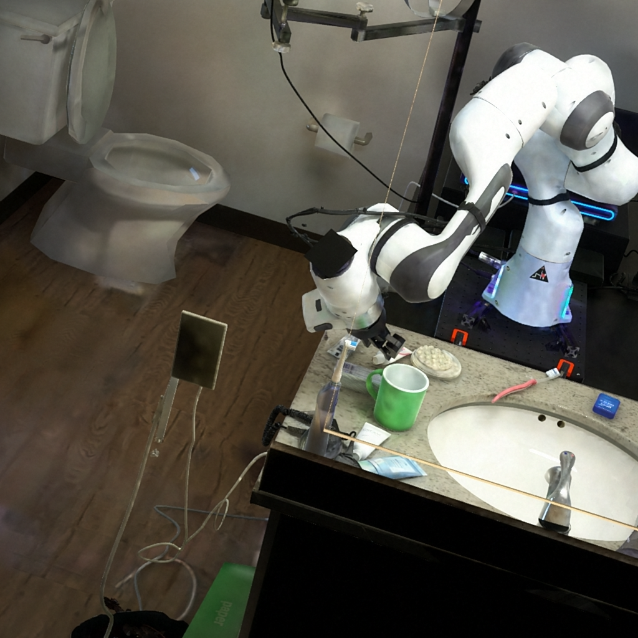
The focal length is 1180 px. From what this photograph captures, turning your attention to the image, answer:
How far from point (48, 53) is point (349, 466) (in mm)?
2037

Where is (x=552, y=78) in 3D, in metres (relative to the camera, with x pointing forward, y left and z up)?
(1.910, -0.378, 0.388)

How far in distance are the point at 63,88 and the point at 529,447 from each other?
6.530 feet

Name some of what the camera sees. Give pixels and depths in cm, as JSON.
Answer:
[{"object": "faucet", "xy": [562, 488], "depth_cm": 172.0}, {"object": "blue floss box", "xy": [602, 407], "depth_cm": 210.2}, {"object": "white cord", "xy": [250, 465], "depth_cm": 182.6}, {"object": "green cup", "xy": [400, 407], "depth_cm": 190.9}]

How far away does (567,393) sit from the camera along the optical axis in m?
2.149

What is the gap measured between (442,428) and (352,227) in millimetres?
459

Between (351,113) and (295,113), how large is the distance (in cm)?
18.8

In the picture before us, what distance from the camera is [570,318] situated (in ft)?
7.921

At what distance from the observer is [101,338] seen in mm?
3474

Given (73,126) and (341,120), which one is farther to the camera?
(341,120)

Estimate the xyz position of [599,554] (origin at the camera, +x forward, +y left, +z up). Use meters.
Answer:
(1.660, -0.394, -0.331)

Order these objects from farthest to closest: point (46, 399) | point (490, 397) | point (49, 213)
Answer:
point (49, 213)
point (46, 399)
point (490, 397)

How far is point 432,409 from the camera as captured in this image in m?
2.017

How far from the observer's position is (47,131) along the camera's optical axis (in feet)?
11.456

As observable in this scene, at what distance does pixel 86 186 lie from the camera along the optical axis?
3599mm

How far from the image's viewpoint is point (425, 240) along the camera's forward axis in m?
1.776

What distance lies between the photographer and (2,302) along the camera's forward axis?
351.8 cm

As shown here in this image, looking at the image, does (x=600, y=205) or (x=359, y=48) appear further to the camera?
(x=359, y=48)
